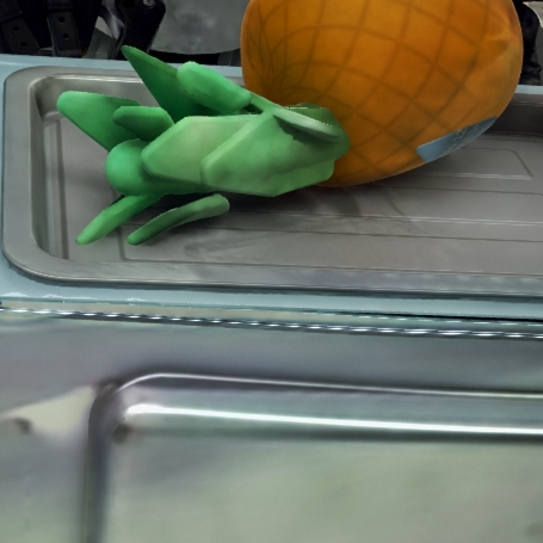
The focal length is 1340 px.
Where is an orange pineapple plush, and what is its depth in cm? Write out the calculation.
Position in the image: (347, 81)
Edge pixels: (100, 145), (514, 7)
Size in the image = √((514 − 100)² + (145 − 7)²) = 436 px
True size ≈ 14.5 cm
Depth = focal length × true size / size in the image = 1340 × 14.5 / 436 = 44.6 cm
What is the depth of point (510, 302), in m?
0.399
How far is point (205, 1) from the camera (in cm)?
100.2
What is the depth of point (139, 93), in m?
0.500
